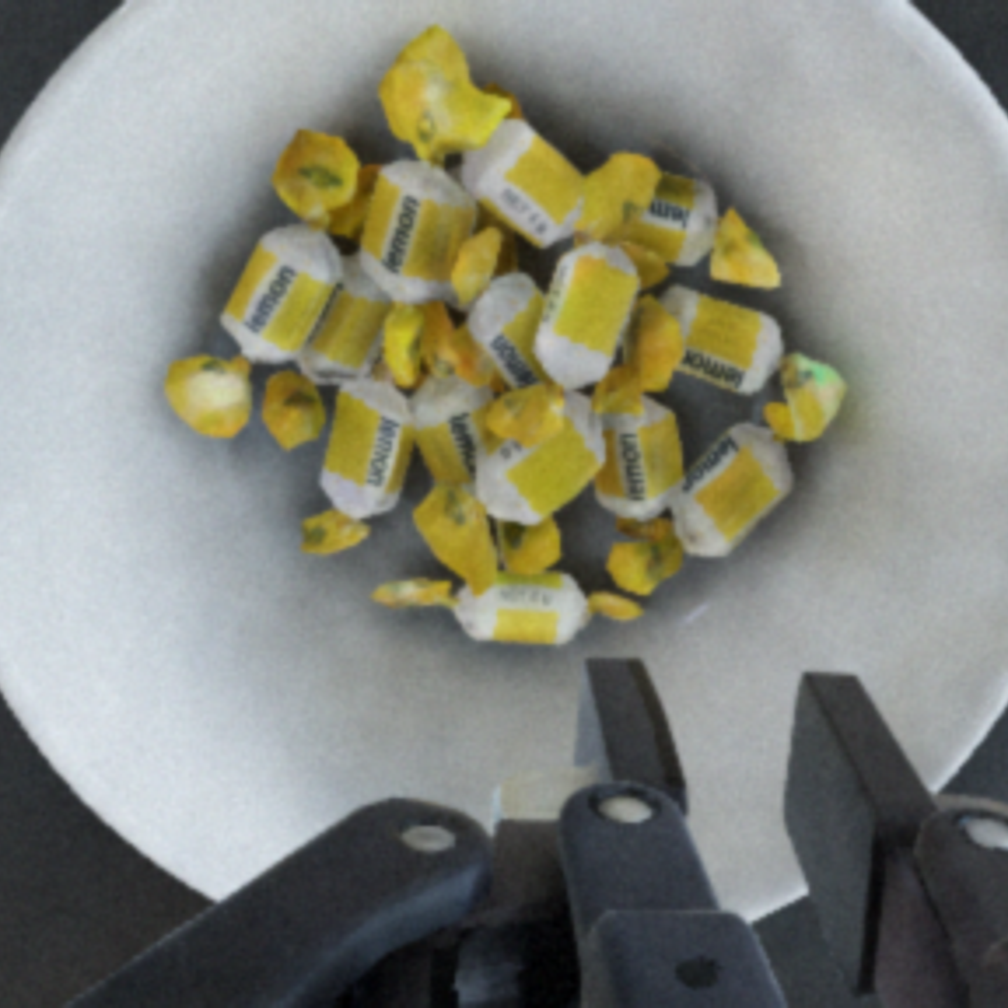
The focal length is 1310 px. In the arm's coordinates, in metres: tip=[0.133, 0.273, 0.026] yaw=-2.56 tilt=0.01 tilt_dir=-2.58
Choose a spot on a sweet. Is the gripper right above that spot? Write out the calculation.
Sweet: at (607, 274)
Spot straight below the gripper: (635, 528)
Error right in the picture ≈ -0.011 m
Error up in the picture ≈ 0.049 m
Picture right, in the arm's axes = (cos(yaw), sin(yaw)) = (cos(-2.56), sin(-2.56)) = (-0.836, -0.549)
Picture up, in the arm's axes = (-sin(yaw), cos(yaw)) = (0.549, -0.836)
Move = error right × picture right + error up × picture up = -0.011 × (-0.836, -0.549) + 0.049 × (0.549, -0.836) = (0.036, -0.035) m
Goal = tip + move = (0.133, 0.273) + (0.036, -0.035) = (0.169, 0.238) m
Length of the move = √(0.036² + (-0.035)²) = 0.050 m
Lined up (within 0.02 m)? 0.050 ≥ 0.02, so no
